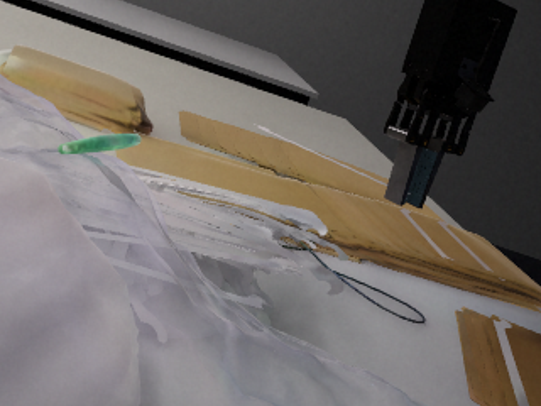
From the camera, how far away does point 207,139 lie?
138.2cm

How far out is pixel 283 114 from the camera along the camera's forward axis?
2131 millimetres

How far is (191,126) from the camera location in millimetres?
1463

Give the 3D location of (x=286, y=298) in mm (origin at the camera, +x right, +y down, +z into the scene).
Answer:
(16, 95, 764)

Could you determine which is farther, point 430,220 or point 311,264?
point 430,220

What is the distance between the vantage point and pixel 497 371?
0.771 metres

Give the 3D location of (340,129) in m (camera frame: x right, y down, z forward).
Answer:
(0.207, -0.218, 2.259)

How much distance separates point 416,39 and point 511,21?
0.344ft

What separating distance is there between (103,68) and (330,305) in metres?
1.169

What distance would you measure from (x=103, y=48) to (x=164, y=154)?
1.102 meters

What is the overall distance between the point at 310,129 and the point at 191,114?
51.0 cm

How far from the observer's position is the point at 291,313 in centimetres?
73.0

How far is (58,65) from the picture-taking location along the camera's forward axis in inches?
53.40

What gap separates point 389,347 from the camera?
2.422 feet

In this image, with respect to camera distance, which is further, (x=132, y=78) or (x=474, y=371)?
(x=132, y=78)

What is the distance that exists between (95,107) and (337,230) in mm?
453

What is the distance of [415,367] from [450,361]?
66mm

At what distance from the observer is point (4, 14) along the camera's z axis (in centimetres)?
208.9

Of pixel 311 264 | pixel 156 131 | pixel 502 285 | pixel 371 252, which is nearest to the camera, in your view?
pixel 311 264

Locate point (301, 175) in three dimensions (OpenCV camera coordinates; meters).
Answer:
(0.055, -0.050, 1.351)

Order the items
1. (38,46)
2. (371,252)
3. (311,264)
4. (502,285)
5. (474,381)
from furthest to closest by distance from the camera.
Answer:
(38,46) > (502,285) > (371,252) > (474,381) > (311,264)

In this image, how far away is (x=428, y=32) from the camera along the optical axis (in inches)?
28.98

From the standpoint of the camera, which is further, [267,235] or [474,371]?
[474,371]
